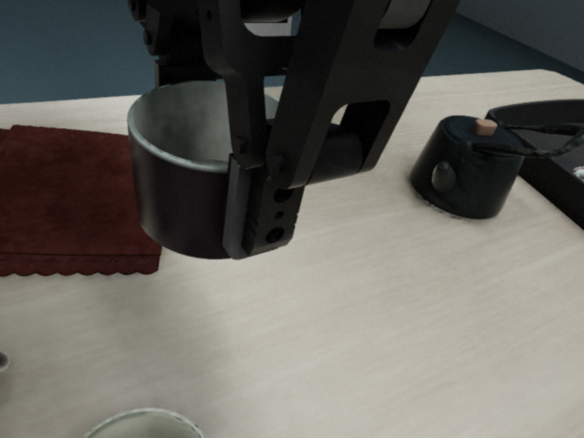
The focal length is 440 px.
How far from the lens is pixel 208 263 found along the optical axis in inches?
11.96

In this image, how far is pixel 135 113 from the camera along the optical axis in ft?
0.479

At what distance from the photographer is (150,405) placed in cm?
22.3

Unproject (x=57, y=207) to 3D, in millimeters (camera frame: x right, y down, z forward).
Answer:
(-165, -8, 310)

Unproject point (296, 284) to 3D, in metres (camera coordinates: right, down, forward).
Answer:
(0.003, 0.045, 0.304)

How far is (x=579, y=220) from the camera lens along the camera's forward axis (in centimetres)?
42.4

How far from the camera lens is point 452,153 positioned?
14.87 inches

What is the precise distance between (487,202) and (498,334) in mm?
131

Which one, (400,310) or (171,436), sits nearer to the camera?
(171,436)

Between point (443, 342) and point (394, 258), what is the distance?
77 millimetres

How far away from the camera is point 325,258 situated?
1.077 ft

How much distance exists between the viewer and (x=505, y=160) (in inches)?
14.48

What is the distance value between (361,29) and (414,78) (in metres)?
0.022

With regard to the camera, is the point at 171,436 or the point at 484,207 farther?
the point at 484,207

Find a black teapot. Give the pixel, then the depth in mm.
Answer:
(448, 163), 364 mm

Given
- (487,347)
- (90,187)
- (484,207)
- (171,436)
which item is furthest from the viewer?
(484,207)

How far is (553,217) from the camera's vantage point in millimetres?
432

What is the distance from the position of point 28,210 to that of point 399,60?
30.0cm
